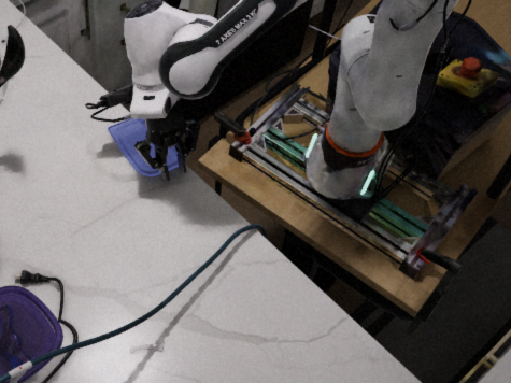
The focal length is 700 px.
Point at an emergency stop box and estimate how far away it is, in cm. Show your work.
Pixel: (478, 80)
Edges: (458, 103), (475, 58)
Size in the image = √((475 − 458)² + (103 − 58)²) = 48 px
Actual size ≈ 10.1 cm
Distance = focal length × actual size ÷ size in the image = 700 × 10.1 ÷ 48 = 147.3 cm
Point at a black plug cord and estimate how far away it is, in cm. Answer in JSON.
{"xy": [26, 274], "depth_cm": 125.6}
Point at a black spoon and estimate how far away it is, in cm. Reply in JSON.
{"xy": [16, 48], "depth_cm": 123.9}
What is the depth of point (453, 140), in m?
1.51
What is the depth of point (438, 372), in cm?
215.9
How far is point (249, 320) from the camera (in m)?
1.24
